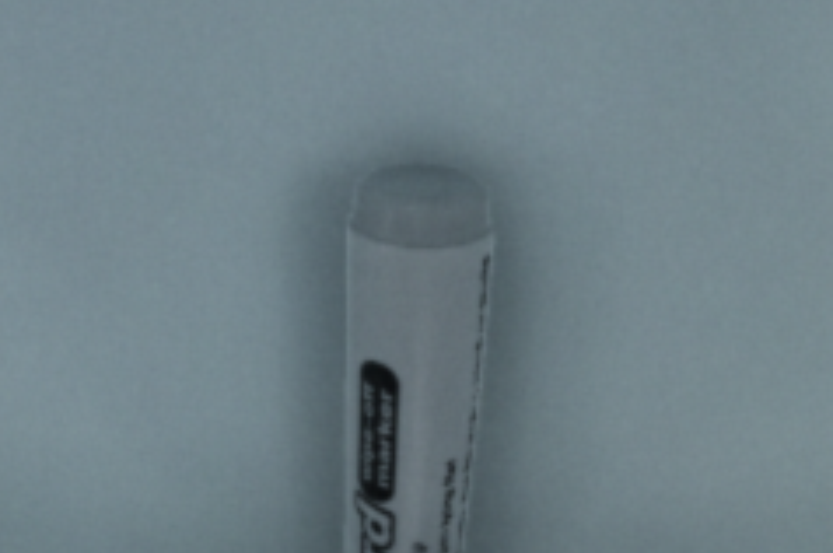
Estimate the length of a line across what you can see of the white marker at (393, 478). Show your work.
Actual size ≈ 1.5 cm
Edge pixels: (346, 478), (471, 480)
Size in the image = sqrt((471 - 346)^2 + (480 - 478)^2) = 125 px
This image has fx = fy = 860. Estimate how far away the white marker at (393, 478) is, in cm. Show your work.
Depth = focal length * actual size / size in the image = 860 * 1.5 / 125 = 10.3 cm
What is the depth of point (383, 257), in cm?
8.8
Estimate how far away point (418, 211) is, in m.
0.086
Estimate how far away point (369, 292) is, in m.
0.092
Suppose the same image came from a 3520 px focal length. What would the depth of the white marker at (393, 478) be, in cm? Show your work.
Depth = focal length * actual size / size in the image = 3520 * 1.5 / 125 = 42.2 cm
